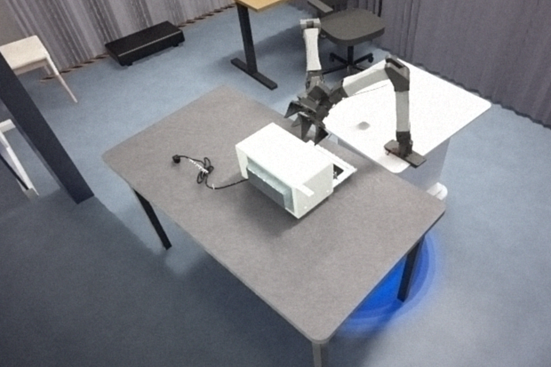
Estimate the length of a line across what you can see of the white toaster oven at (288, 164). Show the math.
Actual span ≈ 40.1 cm
Edge pixels: (251, 136), (328, 194)
Apparent span = √((328 − 251)² + (194 − 136)²) = 96 px
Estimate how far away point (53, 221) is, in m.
2.757
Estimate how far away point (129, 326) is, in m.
2.237
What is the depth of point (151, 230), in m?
2.662
